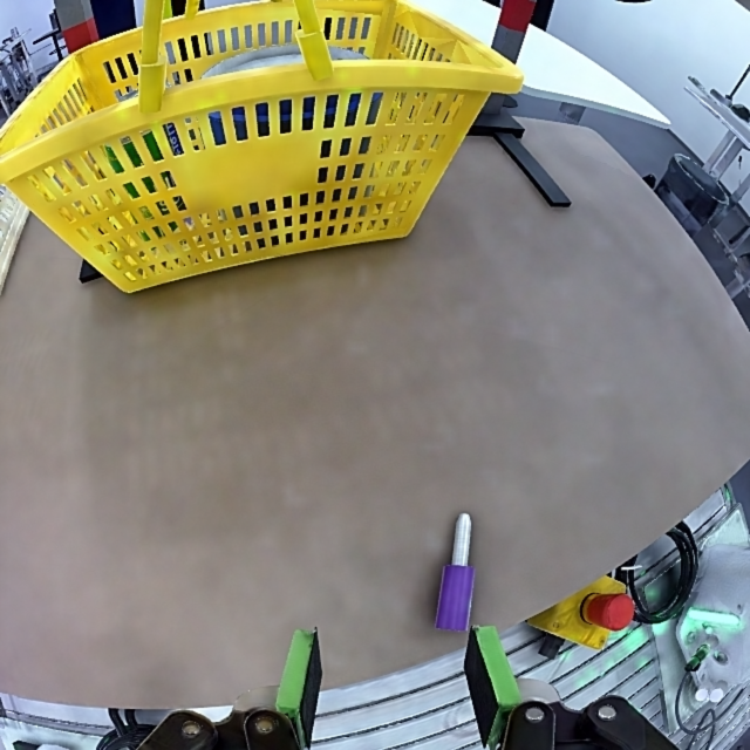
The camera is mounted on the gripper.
Input: How far does the hand need to go straight ahead to be even with the yellow shopping basket located at (264, 165)? Roughly is fine.
Output: roughly 5 inches
Input: Report the yellow shopping basket located at (264, 165)'s offset above or below the gripper's aim line in the end effector's frame. Roughly is fine.
Output: up by 9 inches
Input: From the wrist camera, does the pin located at (457, 609) show up left or right of the gripper?
Output: right
Input: sideways move needed to align with the yellow shopping basket located at (264, 165)? Roughly is fine.
Output: left by 3 inches
Input: If we only count the gripper's forward direction, how far is the pin located at (457, 609) from the fingertips? Roughly is fine.
Output: roughly 3 inches
Input: To point the jaws dead-on at the surface at (224, 313), how much should they move horizontally and vertically in the end effector's frame? Roughly is fine.
Output: left by 5 inches; up by 5 inches
Input: Forward gap along the gripper's axis between gripper tips and the surface at (224, 313)? Roughly is fine.
Output: roughly 8 inches
